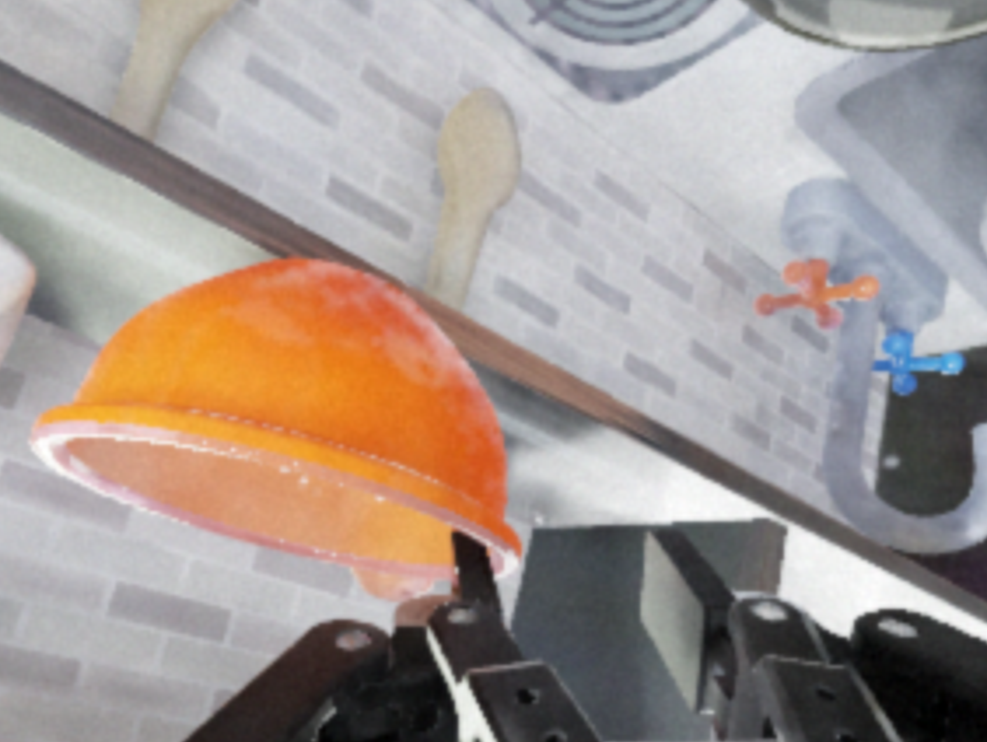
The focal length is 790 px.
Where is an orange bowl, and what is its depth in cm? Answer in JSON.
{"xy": [365, 414], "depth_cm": 13.8}
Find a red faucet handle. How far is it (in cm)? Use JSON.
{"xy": [817, 271], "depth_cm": 40.2}
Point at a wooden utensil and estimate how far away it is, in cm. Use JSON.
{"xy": [484, 173], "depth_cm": 35.2}
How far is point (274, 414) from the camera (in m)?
0.134
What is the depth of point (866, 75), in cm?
33.3
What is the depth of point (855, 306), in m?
0.423
